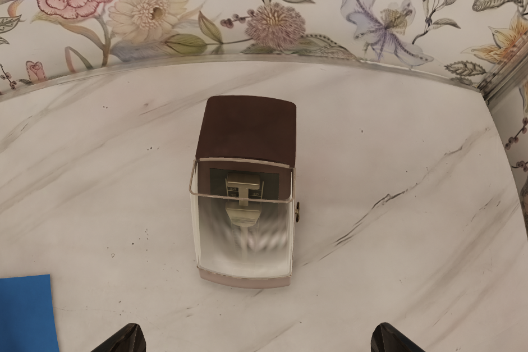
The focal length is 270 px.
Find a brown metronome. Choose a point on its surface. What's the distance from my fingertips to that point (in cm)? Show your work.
Where the fingertips would meet: at (257, 345), depth ≈ 9.3 cm
Brown metronome: at (248, 135), depth ≈ 9.5 cm
Ahead = object depth − fingertip depth = 9.5 − 9.3 = 0.2 cm
Right of the fingertips ≈ -0.3 cm
Down from the fingertips ≈ -7.7 cm
Distance = √(ahead² + right² + down²) = √(0.2² + (-0.3)² + (-7.7)²) = 7.7 cm
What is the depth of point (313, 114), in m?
0.34
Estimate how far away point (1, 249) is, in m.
0.26
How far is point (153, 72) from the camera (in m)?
0.36
